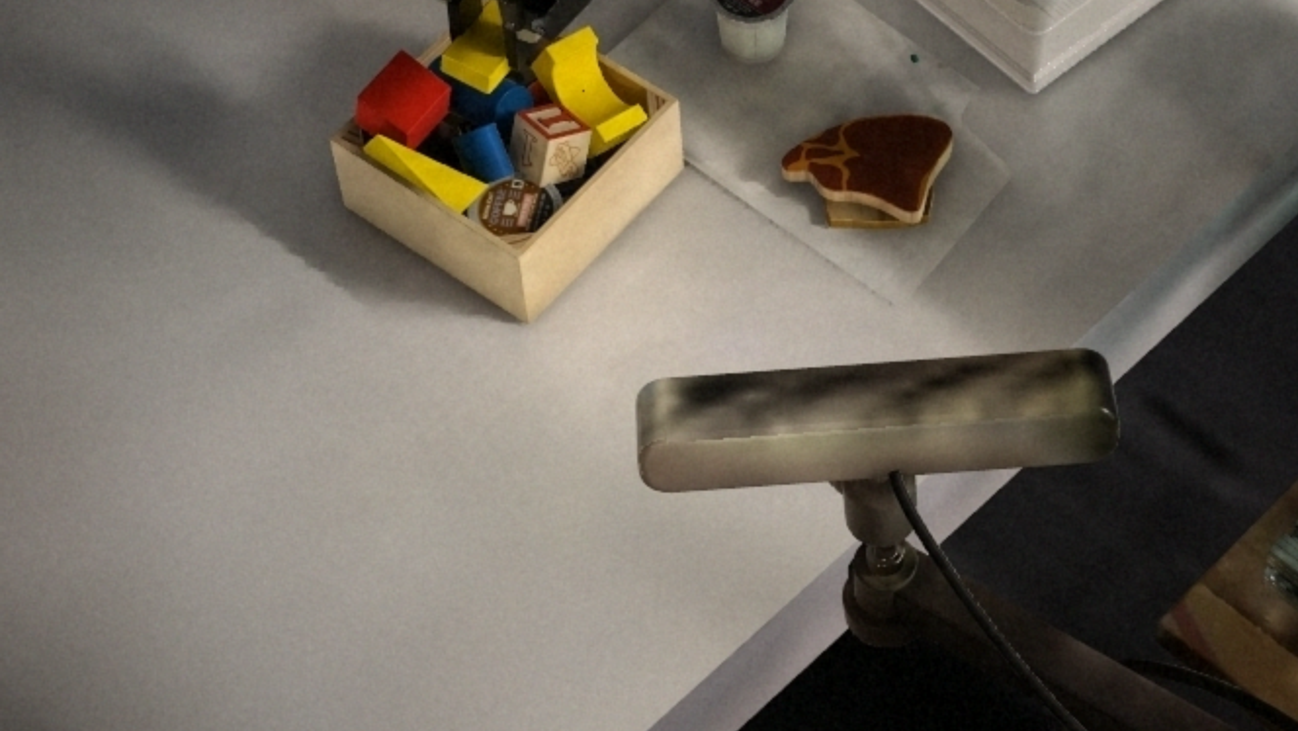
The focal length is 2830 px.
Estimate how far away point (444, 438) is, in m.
1.461
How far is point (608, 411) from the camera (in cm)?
146.9
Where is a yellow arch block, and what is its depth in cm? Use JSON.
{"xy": [577, 69], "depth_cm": 151.3}
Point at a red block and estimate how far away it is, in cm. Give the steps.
Position in the image: (393, 100)
Edges: (374, 78), (431, 130)
Span in the image = √((431 − 374)² + (130 − 78)²) = 77 px
Real span ≈ 4.3 cm
Depth = focal length × real span ÷ span in the image = 2830 × 4.3 ÷ 77 = 158.0 cm
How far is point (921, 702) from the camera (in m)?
2.539
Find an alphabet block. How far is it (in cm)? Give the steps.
Position in the image: (550, 131)
Edges: (510, 137), (588, 151)
Span in the image = √((588 − 510)² + (151 − 137)²) = 79 px
Real span ≈ 4.2 cm
Depth = focal length × real span ÷ span in the image = 2830 × 4.2 ÷ 79 = 150.5 cm
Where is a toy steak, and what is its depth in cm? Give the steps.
Position in the image: (851, 157)
Edges: (810, 136), (937, 175)
Span in the image = √((937 − 810)² + (175 − 136)²) = 133 px
Real span ≈ 7.3 cm
Depth = focal length × real span ÷ span in the image = 2830 × 7.3 ÷ 133 = 155.3 cm
